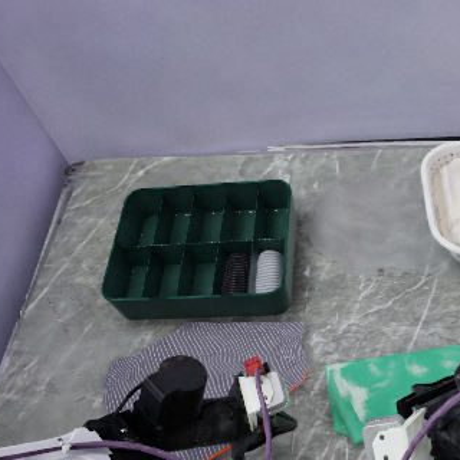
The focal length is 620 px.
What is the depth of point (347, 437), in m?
0.901
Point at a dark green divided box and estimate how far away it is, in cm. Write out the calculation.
Position in the image: (167, 233)
Endpoints: (110, 253), (294, 247)
Size in the image = √((294 − 110)² + (253 − 247)²) = 184 px
Real size ≈ 32.1 cm
Distance = focal length × real size ÷ size in the image = 620 × 32.1 ÷ 184 = 108.2 cm
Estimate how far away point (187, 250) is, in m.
1.073
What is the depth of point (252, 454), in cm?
90.5
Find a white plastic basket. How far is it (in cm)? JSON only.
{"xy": [429, 160], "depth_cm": 108.2}
